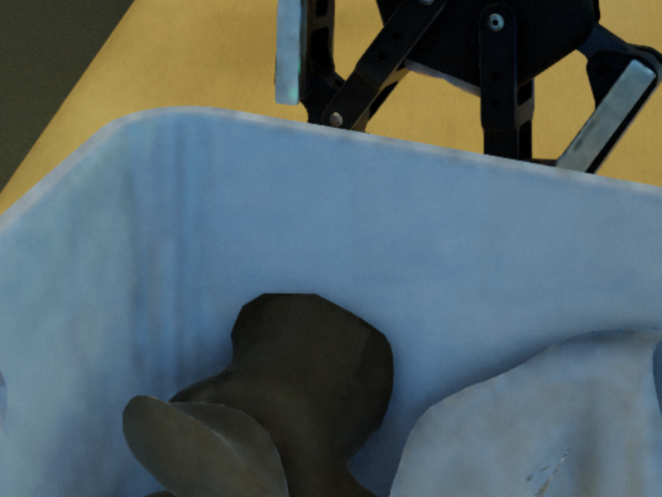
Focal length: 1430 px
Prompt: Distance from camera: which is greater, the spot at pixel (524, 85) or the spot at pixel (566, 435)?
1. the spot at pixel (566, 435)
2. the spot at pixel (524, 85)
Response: 2

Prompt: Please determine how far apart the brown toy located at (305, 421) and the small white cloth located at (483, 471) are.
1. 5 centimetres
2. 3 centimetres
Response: 1

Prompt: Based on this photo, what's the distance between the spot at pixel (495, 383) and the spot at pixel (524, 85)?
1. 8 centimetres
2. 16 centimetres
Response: 2

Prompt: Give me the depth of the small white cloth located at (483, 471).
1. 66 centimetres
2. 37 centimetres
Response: 2

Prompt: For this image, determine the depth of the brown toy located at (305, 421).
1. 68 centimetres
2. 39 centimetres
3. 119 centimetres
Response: 2

